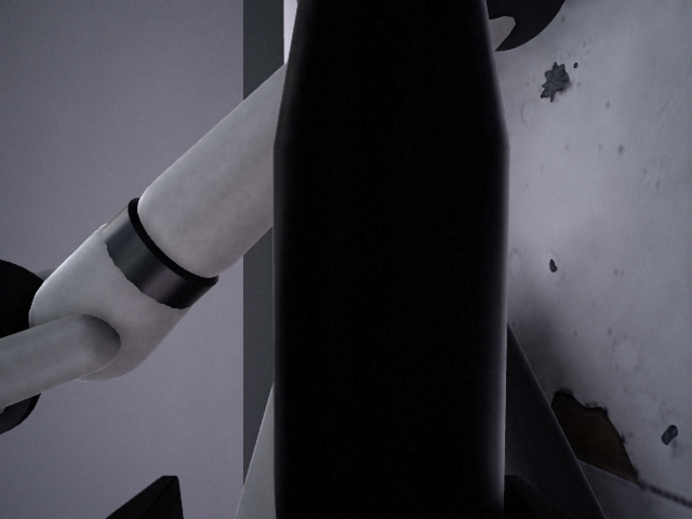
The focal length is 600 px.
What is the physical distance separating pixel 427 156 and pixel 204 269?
0.837ft

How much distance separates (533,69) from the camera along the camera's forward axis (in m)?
0.49

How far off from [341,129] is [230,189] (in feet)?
0.74

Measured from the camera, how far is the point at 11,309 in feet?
1.06

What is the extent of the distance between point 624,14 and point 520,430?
11.00 inches

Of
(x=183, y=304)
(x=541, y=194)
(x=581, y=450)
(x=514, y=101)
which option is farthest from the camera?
(x=514, y=101)

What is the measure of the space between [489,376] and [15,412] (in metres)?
0.33

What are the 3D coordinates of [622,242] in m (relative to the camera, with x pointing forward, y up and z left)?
(0.397, 0.011, -0.183)

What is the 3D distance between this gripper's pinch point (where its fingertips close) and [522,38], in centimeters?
22.5

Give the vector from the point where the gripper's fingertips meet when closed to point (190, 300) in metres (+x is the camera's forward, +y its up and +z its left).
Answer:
(0.213, 0.023, 0.083)

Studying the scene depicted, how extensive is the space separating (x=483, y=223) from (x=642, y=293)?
0.35 meters

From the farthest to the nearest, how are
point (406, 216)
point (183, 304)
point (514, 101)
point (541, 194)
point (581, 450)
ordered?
point (514, 101) → point (541, 194) → point (581, 450) → point (183, 304) → point (406, 216)

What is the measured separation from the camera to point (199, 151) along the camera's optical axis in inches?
11.74

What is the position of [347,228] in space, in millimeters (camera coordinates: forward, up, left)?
(73, 4, 0)

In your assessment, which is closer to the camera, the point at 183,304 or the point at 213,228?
the point at 213,228

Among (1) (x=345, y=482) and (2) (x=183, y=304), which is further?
(2) (x=183, y=304)

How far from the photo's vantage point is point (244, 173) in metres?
0.29

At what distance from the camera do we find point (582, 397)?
1.417 ft

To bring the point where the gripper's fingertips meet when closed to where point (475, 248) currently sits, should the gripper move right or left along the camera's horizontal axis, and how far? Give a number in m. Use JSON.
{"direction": "right", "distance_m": 0.017}

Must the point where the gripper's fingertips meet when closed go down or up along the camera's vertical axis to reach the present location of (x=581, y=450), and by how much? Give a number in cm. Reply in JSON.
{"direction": "down", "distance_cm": 9.3}

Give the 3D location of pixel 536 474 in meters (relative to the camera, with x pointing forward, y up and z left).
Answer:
(0.344, -0.124, -0.110)

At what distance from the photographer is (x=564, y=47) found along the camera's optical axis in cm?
45.1

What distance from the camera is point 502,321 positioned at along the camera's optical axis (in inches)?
3.26

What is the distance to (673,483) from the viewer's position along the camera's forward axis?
0.36 metres

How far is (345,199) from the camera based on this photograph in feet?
0.24
